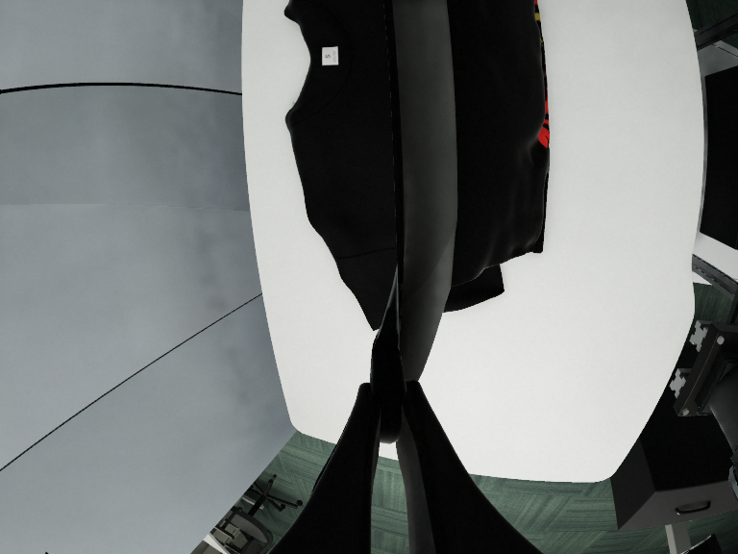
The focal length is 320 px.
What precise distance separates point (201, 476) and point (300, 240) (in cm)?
46.4

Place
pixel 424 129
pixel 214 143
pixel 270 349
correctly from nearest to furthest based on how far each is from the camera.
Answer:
pixel 424 129
pixel 214 143
pixel 270 349

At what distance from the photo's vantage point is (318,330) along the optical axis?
45.0 cm

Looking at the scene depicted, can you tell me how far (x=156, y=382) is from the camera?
37.0 cm

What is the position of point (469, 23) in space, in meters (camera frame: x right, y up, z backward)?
(0.072, 0.183, -0.170)

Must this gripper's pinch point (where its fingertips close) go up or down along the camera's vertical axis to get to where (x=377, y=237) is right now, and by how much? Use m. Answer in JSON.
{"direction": "up", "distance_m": 0.083}

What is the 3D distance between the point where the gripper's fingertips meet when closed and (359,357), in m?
0.357

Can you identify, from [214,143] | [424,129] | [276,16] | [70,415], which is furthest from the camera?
[214,143]

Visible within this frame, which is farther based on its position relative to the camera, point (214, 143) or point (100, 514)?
point (214, 143)

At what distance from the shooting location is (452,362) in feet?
1.281

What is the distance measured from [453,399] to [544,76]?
411mm

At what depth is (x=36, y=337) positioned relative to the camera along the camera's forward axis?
8.21 inches

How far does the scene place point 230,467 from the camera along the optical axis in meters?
0.514

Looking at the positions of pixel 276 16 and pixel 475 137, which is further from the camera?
pixel 276 16

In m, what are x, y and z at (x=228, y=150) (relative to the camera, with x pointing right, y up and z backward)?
(-0.243, 0.218, -0.482)

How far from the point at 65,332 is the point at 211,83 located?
0.441 meters

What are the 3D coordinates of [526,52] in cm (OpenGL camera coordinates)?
(14.0, 19.9, -20.9)

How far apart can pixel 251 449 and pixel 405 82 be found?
0.706 m

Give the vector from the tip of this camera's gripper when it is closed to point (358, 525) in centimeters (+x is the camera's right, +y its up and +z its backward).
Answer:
(-0.7, -0.6, 4.9)

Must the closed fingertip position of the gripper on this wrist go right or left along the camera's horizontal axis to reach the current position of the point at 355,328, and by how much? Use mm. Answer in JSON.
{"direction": "left", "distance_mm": 24}

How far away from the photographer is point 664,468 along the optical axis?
1.391 ft

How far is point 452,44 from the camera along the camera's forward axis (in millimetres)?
169

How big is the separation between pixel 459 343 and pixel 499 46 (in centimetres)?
32.5

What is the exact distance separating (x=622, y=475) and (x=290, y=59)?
3.839 ft

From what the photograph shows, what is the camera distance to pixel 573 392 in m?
0.342

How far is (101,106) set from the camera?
26.0cm

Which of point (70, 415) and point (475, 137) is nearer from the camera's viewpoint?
point (475, 137)
